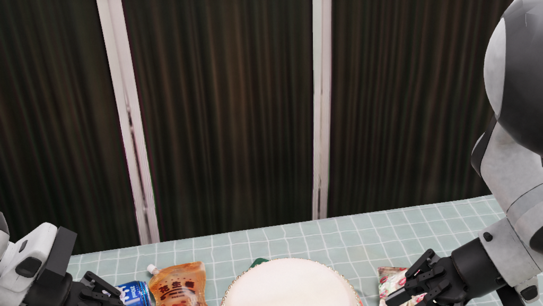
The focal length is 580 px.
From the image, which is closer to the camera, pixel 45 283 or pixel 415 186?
pixel 45 283

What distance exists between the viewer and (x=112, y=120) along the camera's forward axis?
1432mm

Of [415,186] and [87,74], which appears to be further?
[415,186]

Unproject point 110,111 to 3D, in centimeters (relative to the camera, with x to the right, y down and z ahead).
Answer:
(-39.2, -10.0, 141.7)

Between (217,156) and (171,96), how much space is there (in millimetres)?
201

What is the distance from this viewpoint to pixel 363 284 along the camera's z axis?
111.7cm

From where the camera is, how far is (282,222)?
5.475 feet

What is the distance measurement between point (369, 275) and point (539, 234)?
478 mm

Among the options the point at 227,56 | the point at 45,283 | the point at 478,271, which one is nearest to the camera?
the point at 45,283

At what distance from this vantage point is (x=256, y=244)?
1.23 metres

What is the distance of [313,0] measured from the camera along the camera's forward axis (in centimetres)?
134.4

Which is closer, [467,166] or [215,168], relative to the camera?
[467,166]

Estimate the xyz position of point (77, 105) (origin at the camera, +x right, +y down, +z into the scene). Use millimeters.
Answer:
(-458, -112, 1378)

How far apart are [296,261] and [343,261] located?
22.1 cm

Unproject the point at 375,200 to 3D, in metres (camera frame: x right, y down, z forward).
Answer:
(0.285, 0.128, 1.596)

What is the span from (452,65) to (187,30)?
2.009 feet

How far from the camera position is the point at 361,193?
160.1 centimetres

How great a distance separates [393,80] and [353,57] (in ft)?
0.37

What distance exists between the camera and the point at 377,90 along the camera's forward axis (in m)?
1.44

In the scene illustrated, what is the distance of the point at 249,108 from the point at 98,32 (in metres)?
0.40

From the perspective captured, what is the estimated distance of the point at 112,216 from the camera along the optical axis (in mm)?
1574

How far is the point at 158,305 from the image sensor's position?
1.07 meters

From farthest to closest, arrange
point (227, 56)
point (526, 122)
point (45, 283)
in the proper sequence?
point (227, 56), point (45, 283), point (526, 122)
